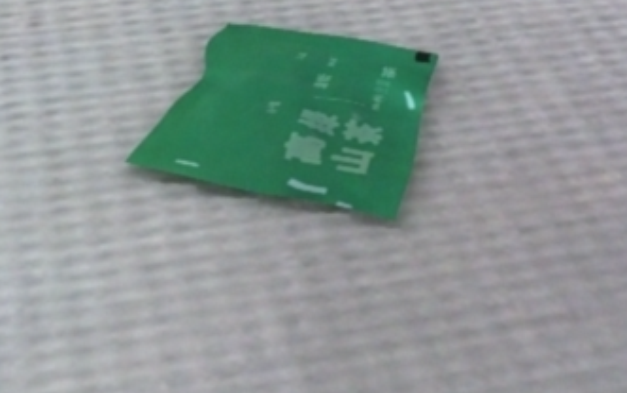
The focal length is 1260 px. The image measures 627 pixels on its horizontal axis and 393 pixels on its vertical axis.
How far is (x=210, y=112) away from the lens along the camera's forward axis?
42.4 cm

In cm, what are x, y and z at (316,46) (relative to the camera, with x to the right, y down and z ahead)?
(0.1, -5.5, 46.3)

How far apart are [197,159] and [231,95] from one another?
3.5cm

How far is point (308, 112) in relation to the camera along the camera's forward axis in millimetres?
425

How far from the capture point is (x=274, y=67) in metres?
0.447

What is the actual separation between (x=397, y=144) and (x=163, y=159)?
7.7cm

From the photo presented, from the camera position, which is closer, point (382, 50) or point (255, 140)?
point (255, 140)

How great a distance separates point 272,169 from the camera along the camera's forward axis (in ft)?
1.325

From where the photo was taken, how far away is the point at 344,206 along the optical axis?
1.286ft

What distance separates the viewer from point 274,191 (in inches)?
15.59

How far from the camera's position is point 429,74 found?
453mm

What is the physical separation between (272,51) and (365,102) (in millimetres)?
44

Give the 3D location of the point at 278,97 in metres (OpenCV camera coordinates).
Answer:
(-0.012, -0.034, 0.430)

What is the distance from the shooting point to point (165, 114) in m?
0.425

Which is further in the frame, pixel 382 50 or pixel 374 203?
pixel 382 50

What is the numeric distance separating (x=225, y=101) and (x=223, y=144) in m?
0.023

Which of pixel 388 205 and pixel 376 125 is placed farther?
pixel 376 125
